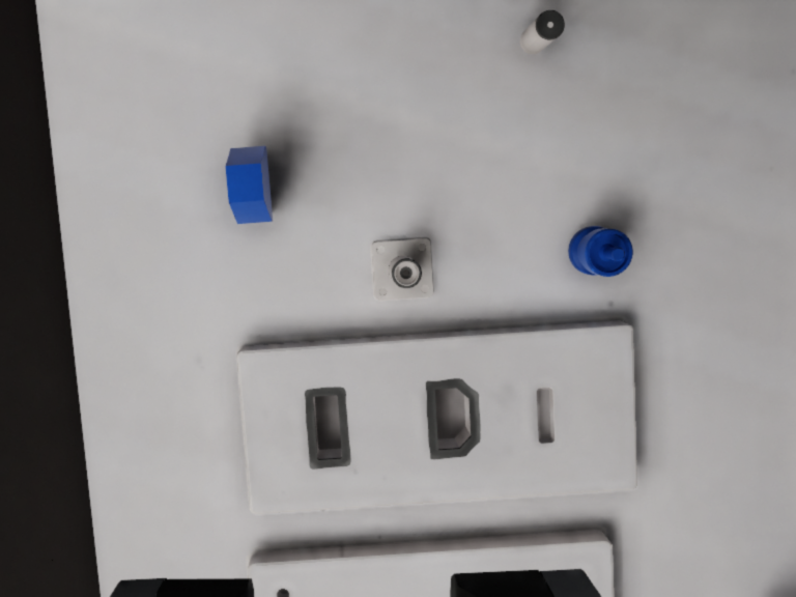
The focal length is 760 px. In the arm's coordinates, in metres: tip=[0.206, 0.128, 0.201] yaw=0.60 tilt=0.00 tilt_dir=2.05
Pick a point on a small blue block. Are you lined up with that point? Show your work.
Small blue block: pixel (251, 160)
Spot straight below the gripper: (348, 379)
Error right in the picture ≈ -0.025 m
Error up in the picture ≈ 0.063 m
Picture right, in the arm's axes = (cos(yaw), sin(yaw)) = (cos(0.60), sin(0.60)) = (0.825, 0.565)
Picture up, in the arm's axes = (-sin(yaw), cos(yaw)) = (-0.565, 0.825)
Move = error right × picture right + error up × picture up = -0.025 × (0.825, 0.565) + 0.063 × (-0.565, 0.825) = (-0.056, 0.038) m
Goal = tip + move = (0.206, 0.128) + (-0.056, 0.038) = (0.150, 0.166) m
Length of the move = √((-0.056)² + 0.038²) = 0.068 m
Lined up (within 0.02 m)? 0.068 ≥ 0.02, so no
